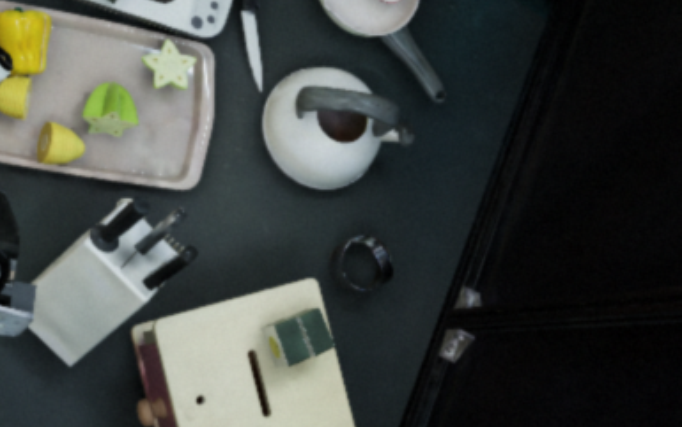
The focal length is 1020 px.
If I'm looking through this camera, how far away is the spot at (73, 224), in cm? Round it.
94 centimetres

I'd like to know the distance between the spot at (397, 149) and the spot at (73, 224). In cm, please. Round it.
34 centimetres

I'm wondering how far the spot at (371, 174) is from the spot at (330, 240). In cm, please. Round it.
8 centimetres

Report the depth value at the spot at (397, 149). In cm, please. Round it.
108 centimetres

Find the distance between the spot at (330, 240) and the camera. In cm, please. Round it.
104 centimetres

What's the depth of the spot at (371, 174) in this frame, in cm? Round it.
106 centimetres

is the spot at (629, 22) nearer to camera compared to the spot at (45, 314)
Return a boolean.
false

Camera-to-spot at (29, 94) range, in cm? Round it.
92 centimetres

